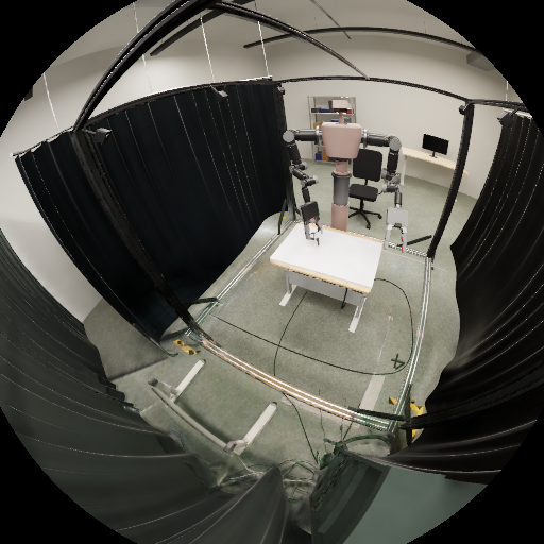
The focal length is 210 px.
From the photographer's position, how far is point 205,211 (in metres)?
2.042

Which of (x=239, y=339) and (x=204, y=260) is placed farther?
(x=204, y=260)

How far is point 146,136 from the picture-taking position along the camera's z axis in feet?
4.068

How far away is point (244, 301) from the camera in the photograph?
2.156 m

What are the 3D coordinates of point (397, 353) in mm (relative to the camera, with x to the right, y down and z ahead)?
(1105, 714, 1509)

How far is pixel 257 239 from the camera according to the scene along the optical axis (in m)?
2.850

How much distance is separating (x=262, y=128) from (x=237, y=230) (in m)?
1.454

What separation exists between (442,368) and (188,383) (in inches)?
89.93

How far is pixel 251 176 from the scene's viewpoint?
8.700 feet

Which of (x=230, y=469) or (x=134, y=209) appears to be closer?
(x=230, y=469)

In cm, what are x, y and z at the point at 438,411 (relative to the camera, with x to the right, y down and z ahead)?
(91.3, 76.7, 70.1)

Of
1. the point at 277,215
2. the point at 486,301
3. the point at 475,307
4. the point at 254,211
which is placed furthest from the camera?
the point at 277,215

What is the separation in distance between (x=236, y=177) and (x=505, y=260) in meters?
2.990

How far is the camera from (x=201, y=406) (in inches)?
56.51

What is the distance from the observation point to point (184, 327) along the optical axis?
79.16 inches

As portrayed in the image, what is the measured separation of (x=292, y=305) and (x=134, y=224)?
1.645 m

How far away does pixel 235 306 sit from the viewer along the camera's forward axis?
2.124m

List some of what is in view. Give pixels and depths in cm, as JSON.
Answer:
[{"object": "chair", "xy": [368, 157], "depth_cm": 245.0}]
